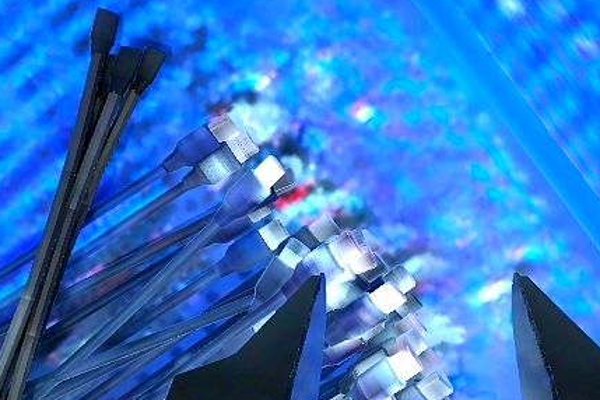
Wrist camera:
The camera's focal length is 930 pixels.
What is the full left/right, up/down, forward/back move of the jaws toward the dark grey wire at (14, 330)?
1) 12.5 cm to the right, then 9.4 cm up, then 13.2 cm forward
2) 12.5 cm to the left, then 9.4 cm down, then 13.2 cm forward
3) 12.5 cm to the right, then 9.4 cm down, then 13.2 cm forward
4) 12.5 cm to the left, then 9.4 cm up, then 13.2 cm forward
2
Am I, at my fingertips, closer than 50 cm to the dark grey cable plug at (105, 25)?
1) No
2) Yes
2
Give the straight-line distance between point (267, 137) and the tool tip.
1) 19.5 cm
2) 10.8 cm
1
